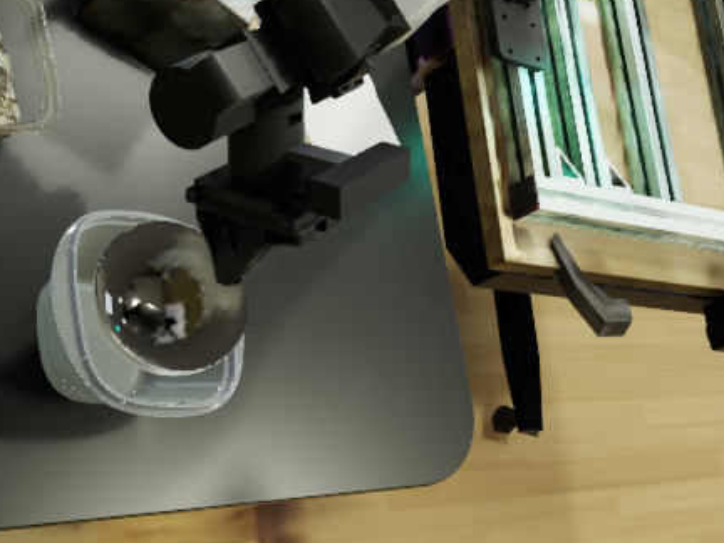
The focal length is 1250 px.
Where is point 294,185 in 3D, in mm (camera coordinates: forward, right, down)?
(920, -50, -63)

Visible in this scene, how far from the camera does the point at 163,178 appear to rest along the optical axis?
3.633ft

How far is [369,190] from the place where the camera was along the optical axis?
2.872 ft

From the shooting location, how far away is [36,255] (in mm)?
1012

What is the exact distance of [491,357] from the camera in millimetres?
2300

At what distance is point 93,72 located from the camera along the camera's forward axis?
3.603 ft

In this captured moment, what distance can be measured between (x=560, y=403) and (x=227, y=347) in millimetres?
1487

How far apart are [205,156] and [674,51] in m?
0.697

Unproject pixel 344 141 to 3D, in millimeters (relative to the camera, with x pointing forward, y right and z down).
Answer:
(1243, -17, -129)

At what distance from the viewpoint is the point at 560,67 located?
1.358 meters

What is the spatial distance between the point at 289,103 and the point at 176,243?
0.177 m

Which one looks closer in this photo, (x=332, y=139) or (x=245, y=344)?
(x=245, y=344)

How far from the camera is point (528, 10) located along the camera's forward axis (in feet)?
4.351

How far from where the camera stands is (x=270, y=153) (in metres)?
0.899

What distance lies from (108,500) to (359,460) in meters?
0.251

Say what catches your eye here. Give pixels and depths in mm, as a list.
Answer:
- shiny silver container [160, 262]: 1007 mm
